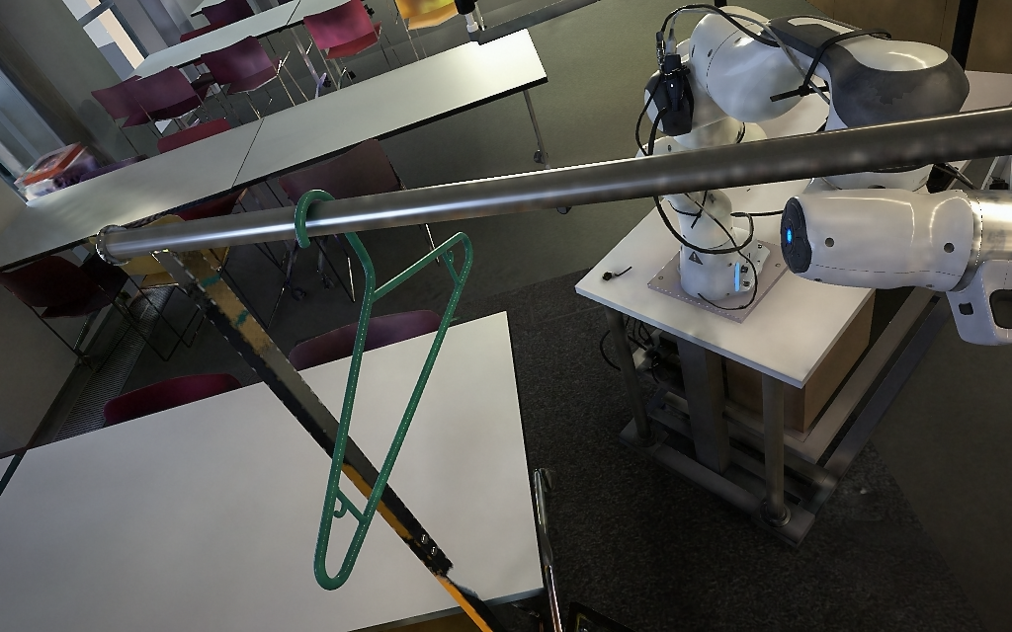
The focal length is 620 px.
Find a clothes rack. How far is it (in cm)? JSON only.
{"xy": [675, 171], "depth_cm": 37.5}
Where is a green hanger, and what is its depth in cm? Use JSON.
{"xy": [366, 261], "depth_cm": 54.5}
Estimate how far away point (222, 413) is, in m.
1.710
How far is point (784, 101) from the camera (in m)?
0.730
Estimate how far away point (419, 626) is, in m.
1.446
